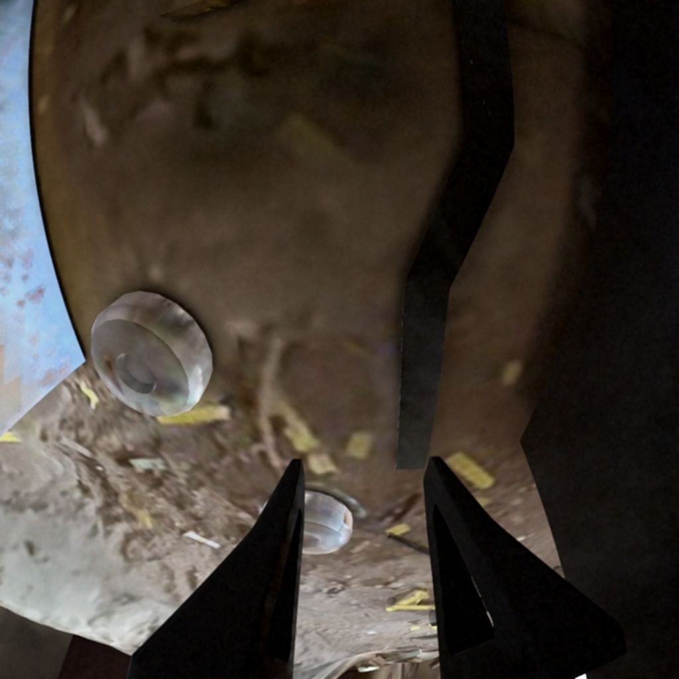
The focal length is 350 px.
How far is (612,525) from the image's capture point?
0.274 feet

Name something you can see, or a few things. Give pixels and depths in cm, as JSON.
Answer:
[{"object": "long black strip", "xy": [457, 208], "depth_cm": 13.1}, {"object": "round translucent disc", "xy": [156, 359], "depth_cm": 16.2}]

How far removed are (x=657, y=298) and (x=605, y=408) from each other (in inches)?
1.83

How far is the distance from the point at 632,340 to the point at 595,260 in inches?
1.53

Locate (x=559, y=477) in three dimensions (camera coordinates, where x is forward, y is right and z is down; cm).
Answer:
(12.6, 10.0, 6.3)

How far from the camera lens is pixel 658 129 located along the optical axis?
62 mm

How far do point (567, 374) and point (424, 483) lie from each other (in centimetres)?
8.4

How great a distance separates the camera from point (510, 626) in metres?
0.042

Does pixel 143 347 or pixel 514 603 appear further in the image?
pixel 143 347

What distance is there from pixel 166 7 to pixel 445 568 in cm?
23.1

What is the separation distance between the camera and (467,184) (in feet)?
0.411

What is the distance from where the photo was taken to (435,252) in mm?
142

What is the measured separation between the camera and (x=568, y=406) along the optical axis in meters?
0.128

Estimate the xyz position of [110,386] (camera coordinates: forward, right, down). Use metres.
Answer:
(0.178, -0.140, 0.029)

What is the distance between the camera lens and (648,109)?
63 millimetres

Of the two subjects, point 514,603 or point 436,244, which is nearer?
point 514,603

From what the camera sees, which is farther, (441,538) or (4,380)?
(4,380)

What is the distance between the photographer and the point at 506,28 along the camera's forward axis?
8.9 centimetres
